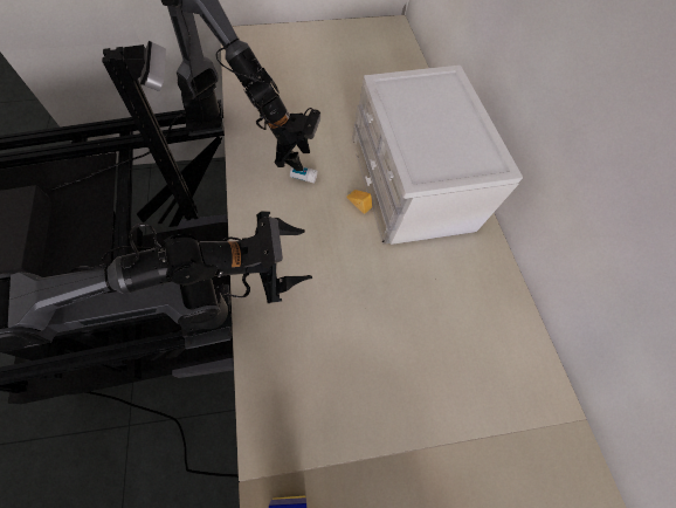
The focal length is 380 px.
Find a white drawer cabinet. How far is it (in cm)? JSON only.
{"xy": [445, 157], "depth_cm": 79.1}
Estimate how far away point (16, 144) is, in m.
1.10
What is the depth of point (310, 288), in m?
0.89
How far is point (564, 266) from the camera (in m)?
0.77
